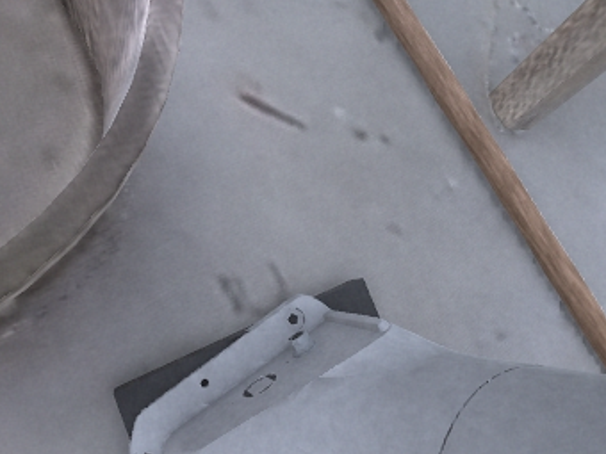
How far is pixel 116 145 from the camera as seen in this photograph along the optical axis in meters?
0.09

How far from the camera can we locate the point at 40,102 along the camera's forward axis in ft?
0.53

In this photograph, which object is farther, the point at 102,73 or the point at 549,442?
the point at 102,73

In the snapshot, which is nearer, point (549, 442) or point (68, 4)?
point (549, 442)

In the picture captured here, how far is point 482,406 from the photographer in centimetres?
13.1

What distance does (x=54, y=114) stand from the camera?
164 mm

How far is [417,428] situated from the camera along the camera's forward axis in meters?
0.14

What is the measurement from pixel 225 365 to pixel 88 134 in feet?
0.55

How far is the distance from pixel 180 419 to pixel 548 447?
7.23 inches

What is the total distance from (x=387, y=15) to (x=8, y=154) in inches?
14.59

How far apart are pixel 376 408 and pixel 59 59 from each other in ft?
0.79

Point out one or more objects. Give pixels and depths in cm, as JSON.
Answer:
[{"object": "brown wooden pole", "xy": [419, 54], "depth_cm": 38.6}]

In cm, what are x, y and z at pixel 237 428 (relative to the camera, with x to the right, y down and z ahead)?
(-3.6, 10.4, 16.4)

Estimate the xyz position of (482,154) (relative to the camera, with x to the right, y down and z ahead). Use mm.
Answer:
(164, -68, 393)

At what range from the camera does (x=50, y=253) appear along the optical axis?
7.5cm

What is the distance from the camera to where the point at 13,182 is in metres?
0.15

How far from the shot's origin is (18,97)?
15.8 centimetres
